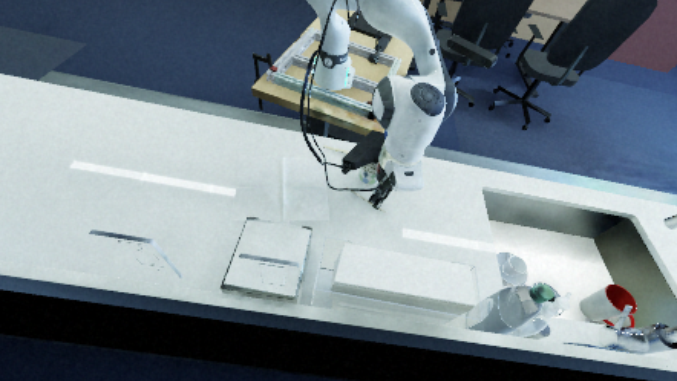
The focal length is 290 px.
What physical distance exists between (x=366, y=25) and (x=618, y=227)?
5.205ft

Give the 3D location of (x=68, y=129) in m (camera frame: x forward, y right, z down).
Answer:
(0.844, -0.741, -0.161)

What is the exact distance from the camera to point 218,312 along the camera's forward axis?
0.526 metres

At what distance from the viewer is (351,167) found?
635mm

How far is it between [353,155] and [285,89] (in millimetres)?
806

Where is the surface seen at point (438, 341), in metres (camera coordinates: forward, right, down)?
(0.519, 0.197, 0.298)

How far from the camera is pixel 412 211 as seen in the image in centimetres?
81.1

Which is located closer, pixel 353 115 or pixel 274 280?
pixel 274 280

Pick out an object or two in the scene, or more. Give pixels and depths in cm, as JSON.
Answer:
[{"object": "white paper towel", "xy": [307, 198], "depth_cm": 79.2}, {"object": "cup", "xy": [605, 300], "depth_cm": 77.7}]

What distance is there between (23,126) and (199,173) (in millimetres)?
487

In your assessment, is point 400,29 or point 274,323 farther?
point 400,29

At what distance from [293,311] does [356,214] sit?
1.126 feet

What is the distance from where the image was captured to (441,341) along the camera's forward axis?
517 mm

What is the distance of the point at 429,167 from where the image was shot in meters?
0.940

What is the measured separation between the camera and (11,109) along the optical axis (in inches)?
34.00

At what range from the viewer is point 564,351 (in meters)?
0.506

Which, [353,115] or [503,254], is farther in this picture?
[353,115]

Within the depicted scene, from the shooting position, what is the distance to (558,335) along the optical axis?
62.4cm
